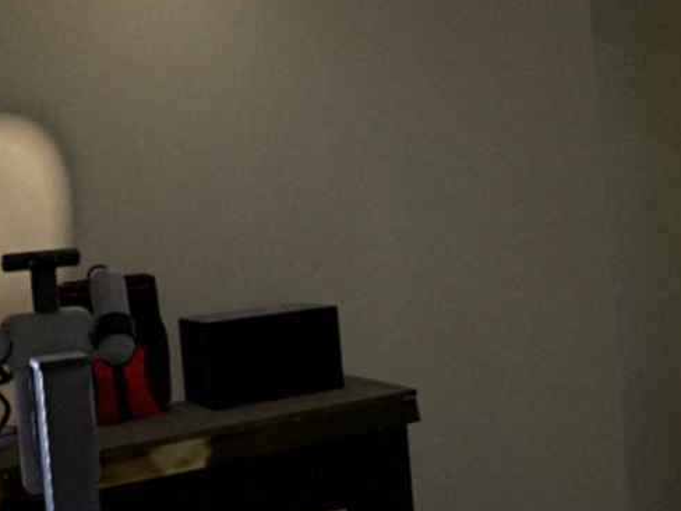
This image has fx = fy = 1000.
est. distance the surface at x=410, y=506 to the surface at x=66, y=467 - 1.51 metres.
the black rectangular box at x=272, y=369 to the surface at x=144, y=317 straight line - 0.46 metres.
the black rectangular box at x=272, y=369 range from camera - 3.35 metres.
